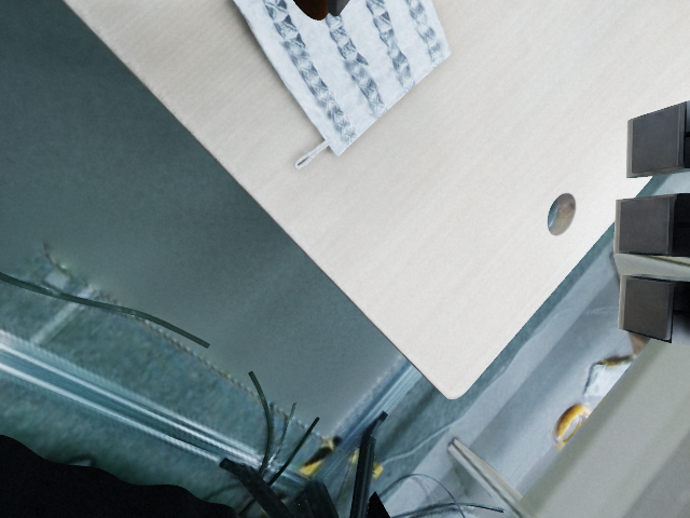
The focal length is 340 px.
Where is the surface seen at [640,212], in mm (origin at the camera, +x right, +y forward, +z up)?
(144, 165, 23)

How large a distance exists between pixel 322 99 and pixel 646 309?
22.8 cm

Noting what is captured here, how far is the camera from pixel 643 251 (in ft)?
0.540

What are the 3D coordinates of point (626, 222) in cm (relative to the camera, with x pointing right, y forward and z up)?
(14.3, 17.1, 1.8)

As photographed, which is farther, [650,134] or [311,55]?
[311,55]

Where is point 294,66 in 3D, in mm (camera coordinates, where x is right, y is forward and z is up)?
(-34, 231, 132)

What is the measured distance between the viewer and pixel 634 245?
168 millimetres

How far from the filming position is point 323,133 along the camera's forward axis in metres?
0.252

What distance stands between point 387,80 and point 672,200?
0.635 feet

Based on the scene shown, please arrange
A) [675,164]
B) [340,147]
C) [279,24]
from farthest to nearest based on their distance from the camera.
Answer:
1. [340,147]
2. [279,24]
3. [675,164]

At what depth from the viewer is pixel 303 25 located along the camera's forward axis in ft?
0.740

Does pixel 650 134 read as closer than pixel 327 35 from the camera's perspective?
Yes

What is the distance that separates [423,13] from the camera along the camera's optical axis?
259mm

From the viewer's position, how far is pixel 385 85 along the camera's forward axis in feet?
0.858

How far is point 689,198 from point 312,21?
23.3 cm

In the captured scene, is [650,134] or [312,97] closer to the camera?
[650,134]

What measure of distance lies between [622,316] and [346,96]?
22.1 centimetres

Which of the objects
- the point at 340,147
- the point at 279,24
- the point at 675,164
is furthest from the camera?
the point at 340,147

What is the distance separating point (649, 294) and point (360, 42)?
0.767ft

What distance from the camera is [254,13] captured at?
0.212m

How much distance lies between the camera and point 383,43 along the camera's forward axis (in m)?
0.251

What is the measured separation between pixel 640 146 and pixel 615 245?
0.051 metres

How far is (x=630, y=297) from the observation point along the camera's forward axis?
0.168 meters
